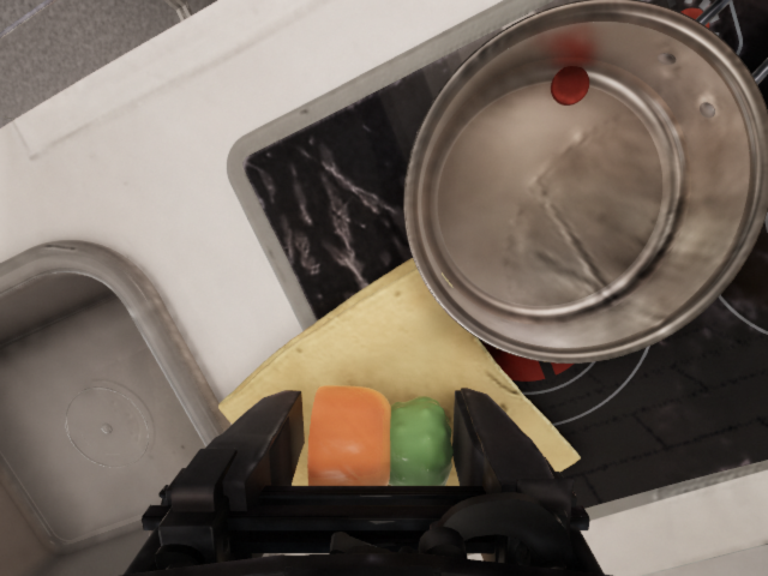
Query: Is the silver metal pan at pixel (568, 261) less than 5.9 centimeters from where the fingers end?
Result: nope
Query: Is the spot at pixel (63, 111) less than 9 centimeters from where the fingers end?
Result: nope
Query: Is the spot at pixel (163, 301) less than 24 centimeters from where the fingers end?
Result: yep
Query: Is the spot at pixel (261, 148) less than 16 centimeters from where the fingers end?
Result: yep
